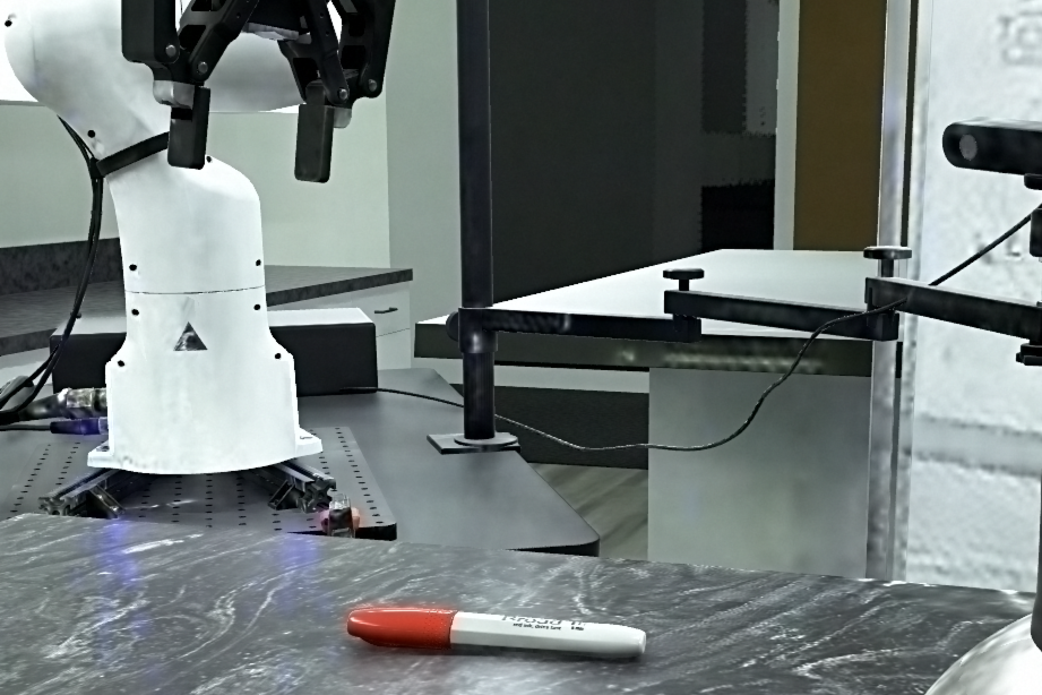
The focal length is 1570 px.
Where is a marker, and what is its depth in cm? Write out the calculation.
Pixel: (514, 638)
Edges: (450, 630), (645, 641)
Span in the image = sqrt((645 - 450)^2 + (641 - 630)^2) = 195 px
Physical span: about 8.9 cm
Distance = focal length * physical span / span in the image = 1570 * 8.9 / 195 = 71.7 cm
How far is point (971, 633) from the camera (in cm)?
74.4
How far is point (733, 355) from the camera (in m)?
1.912
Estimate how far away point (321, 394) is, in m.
1.909
